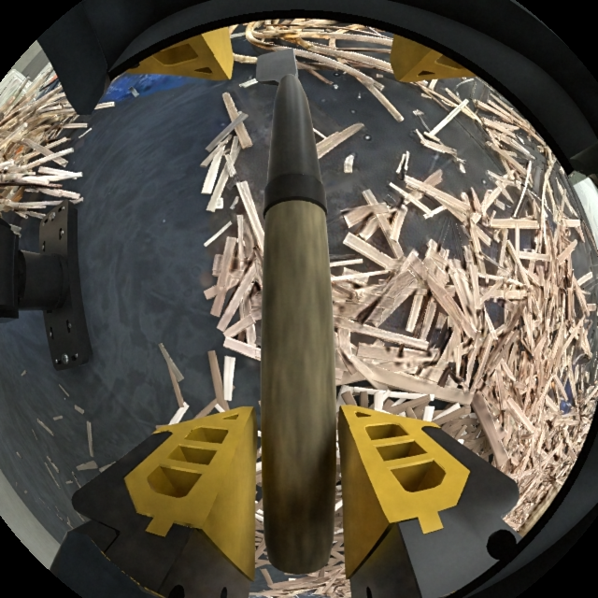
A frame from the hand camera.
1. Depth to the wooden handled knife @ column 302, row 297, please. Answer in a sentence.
The wooden handled knife @ column 302, row 297 has a depth from the camera of 8.3 centimetres.
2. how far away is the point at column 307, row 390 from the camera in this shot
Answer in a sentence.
The range from the camera to the point at column 307, row 390 is 7.5 centimetres.
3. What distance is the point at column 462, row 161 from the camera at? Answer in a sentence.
From the viewpoint of this photo, the point at column 462, row 161 is 20.7 centimetres away.
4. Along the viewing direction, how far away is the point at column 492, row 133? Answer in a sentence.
In this image, the depth of the point at column 492, row 133 is roughly 20.5 centimetres.
